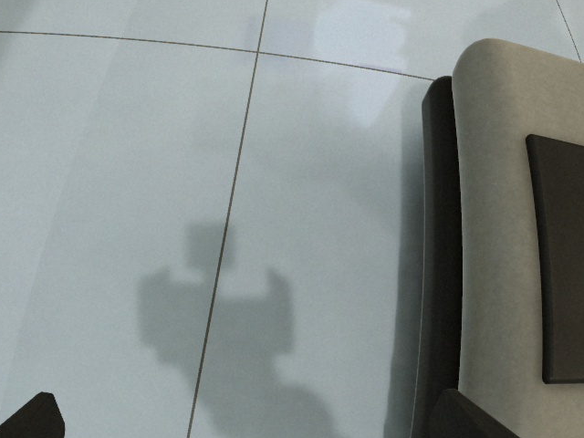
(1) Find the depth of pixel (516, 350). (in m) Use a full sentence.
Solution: Pixel (516, 350) has a depth from the camera of 0.299 m.
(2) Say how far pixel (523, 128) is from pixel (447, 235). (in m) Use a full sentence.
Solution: In the real scene, pixel (523, 128) and pixel (447, 235) are separated by 0.119 m, point to point.
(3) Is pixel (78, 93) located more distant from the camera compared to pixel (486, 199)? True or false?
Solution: True.
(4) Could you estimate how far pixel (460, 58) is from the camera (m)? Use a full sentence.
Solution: Pixel (460, 58) has a depth from the camera of 0.437 m.
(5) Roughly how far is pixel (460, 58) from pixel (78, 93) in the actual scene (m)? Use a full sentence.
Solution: The distance from pixel (460, 58) to pixel (78, 93) is 0.474 m.
